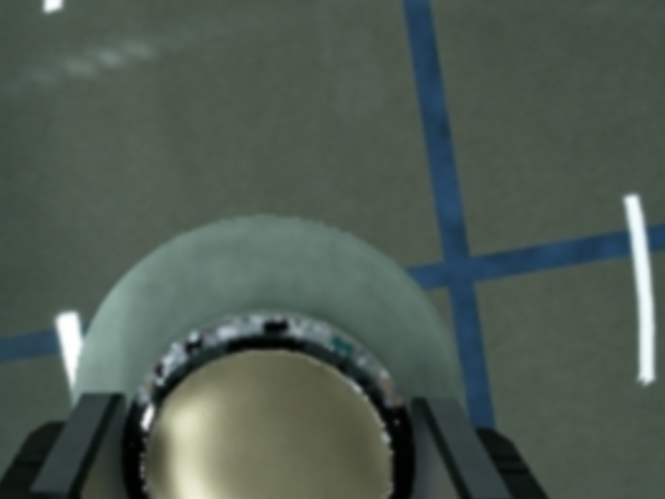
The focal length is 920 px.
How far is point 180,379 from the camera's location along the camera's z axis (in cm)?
14.4

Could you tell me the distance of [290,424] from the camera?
14.6 centimetres

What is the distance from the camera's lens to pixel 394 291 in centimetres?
16.7

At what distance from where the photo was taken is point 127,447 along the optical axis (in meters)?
0.148

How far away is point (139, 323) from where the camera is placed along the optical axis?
6.44 inches

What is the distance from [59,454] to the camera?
4.99 inches
